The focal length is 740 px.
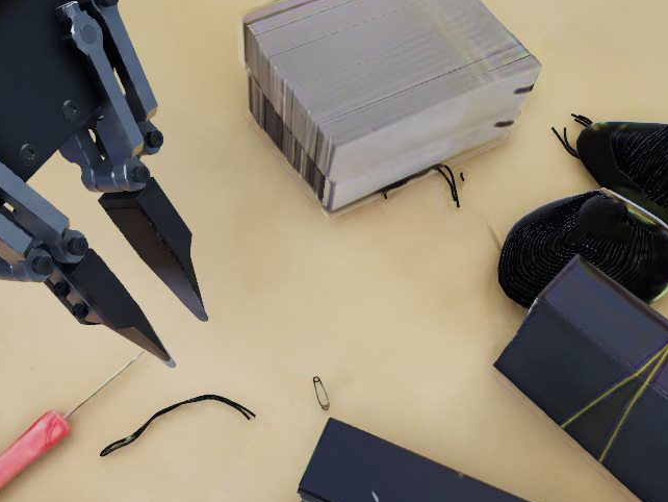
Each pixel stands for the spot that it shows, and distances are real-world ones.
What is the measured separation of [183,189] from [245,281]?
74 mm

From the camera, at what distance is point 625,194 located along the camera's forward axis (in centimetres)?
45.1

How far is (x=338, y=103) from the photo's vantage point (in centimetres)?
39.6

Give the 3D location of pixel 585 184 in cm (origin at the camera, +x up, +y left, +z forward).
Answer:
(4.0, -15.3, 47.2)

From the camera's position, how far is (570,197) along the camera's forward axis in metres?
0.446

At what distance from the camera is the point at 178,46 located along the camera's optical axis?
0.508 metres

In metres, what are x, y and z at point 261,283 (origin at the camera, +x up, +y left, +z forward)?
(-0.019, 0.041, 0.417)

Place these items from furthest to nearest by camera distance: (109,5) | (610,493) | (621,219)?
(621,219) → (610,493) → (109,5)

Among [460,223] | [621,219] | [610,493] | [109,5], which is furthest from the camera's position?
[460,223]

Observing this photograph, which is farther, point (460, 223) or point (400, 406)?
point (460, 223)

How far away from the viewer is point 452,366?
40.1 cm

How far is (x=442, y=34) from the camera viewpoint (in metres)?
0.428

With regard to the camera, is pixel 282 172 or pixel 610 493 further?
pixel 282 172

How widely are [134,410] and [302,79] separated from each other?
195 mm

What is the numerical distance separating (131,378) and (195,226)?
0.100 meters

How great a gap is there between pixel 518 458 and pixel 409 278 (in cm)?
11.4

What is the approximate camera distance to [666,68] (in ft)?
1.741

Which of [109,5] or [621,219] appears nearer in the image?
[109,5]

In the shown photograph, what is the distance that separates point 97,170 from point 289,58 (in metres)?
0.192

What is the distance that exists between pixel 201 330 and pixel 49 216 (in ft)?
0.665

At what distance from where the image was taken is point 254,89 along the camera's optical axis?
1.494ft

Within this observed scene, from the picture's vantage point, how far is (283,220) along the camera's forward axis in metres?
0.441

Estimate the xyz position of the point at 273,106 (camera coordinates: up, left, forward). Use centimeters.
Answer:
(8.3, 3.6, 43.5)
